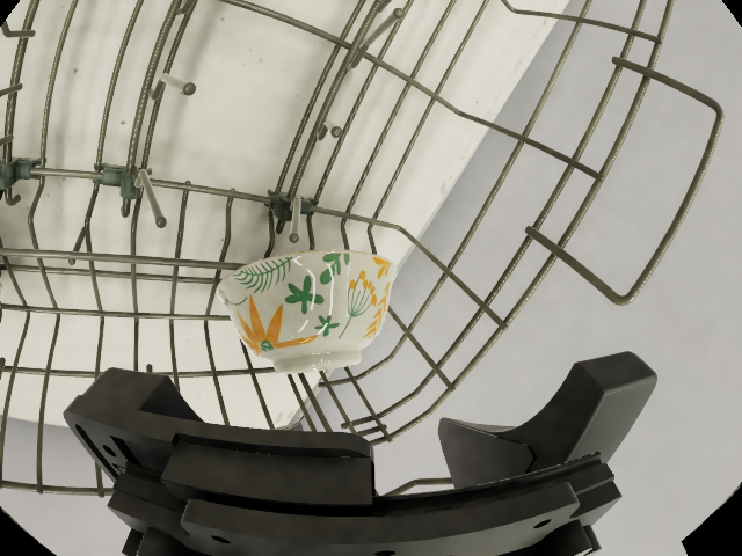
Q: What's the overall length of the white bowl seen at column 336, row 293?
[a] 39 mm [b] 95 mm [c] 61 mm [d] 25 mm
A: b
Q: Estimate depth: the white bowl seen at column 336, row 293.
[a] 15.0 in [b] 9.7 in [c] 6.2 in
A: c
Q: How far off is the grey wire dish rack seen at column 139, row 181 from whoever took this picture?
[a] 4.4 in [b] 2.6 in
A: a
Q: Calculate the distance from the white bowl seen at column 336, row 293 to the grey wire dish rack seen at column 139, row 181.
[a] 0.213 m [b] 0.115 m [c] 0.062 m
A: b
